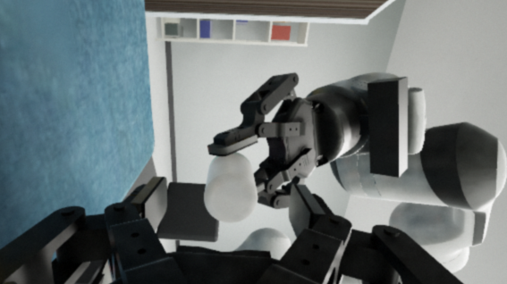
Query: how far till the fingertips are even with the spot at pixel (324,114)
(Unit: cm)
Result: 12.2
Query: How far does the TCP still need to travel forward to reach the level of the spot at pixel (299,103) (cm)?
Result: 11.3
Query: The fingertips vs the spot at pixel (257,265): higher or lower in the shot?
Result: Higher.
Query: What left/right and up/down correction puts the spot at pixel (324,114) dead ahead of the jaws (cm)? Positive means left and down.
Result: [-9.1, -3.3]
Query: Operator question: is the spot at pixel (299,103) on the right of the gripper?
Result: Yep.
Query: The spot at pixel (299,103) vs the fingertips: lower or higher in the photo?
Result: Higher.
